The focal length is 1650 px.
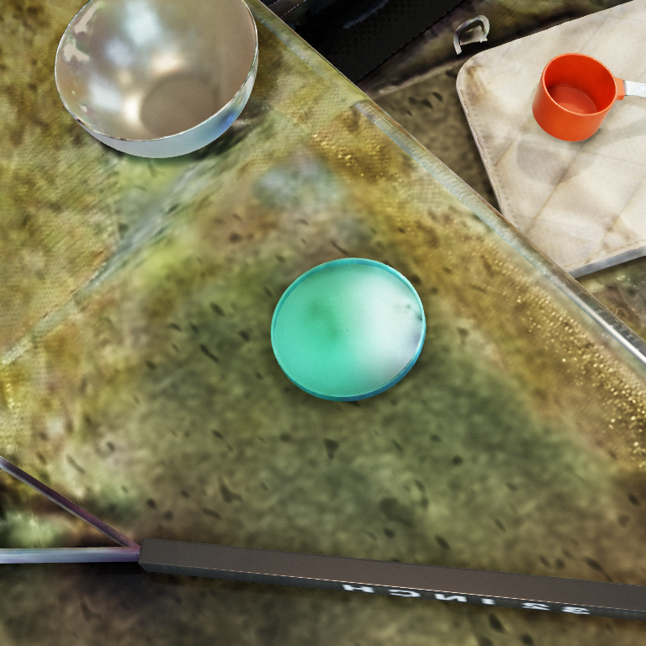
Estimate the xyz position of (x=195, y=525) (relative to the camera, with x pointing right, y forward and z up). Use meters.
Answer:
(-0.068, 0.879, -0.108)

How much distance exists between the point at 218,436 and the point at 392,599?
0.134m

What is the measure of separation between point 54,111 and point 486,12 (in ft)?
1.181

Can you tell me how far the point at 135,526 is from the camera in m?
0.884

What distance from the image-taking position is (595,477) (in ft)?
2.808

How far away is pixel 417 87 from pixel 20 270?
0.360 m

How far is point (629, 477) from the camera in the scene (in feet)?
2.798

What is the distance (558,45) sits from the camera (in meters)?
1.179

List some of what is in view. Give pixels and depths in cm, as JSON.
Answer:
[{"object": "orange scoop", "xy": [567, 92], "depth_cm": 115.1}, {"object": "silver metal bowl", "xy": [143, 84], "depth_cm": 101.2}, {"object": "green lid", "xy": [356, 332], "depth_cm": 91.3}]

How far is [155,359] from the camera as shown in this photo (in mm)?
928

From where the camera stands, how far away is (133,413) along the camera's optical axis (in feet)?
3.003

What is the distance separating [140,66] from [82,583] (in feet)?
1.070

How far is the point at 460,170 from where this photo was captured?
3.789 feet

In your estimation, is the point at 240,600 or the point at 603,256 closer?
the point at 240,600

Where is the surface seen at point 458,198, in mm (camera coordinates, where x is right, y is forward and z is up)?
(77, 944, 71)

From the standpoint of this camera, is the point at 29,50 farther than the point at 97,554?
Yes

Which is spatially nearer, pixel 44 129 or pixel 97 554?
pixel 97 554

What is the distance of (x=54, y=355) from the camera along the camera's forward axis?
0.940 metres
